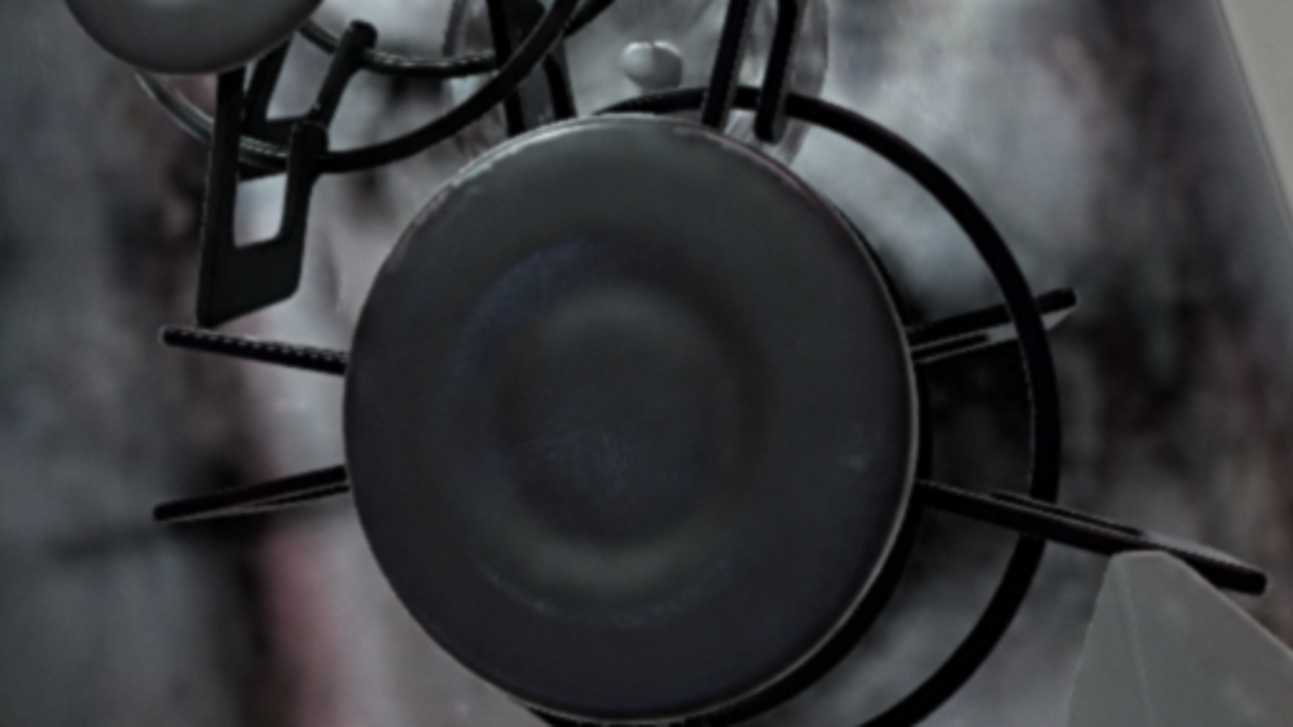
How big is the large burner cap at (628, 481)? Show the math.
True size: about 10.0 cm
Endpoints: (628, 113), (628, 724)
Size in the image = 724 - 113 = 611 px
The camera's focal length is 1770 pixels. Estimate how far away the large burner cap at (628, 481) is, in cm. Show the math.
Distance = focal length * true size / size in the image = 1770 * 10.0 / 611 = 29.0 cm
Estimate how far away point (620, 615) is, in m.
0.288
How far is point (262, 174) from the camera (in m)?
0.424
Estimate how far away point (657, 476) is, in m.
0.290
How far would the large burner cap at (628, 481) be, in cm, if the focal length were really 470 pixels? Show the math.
Distance = focal length * true size / size in the image = 470 * 10.0 / 611 = 7.7 cm
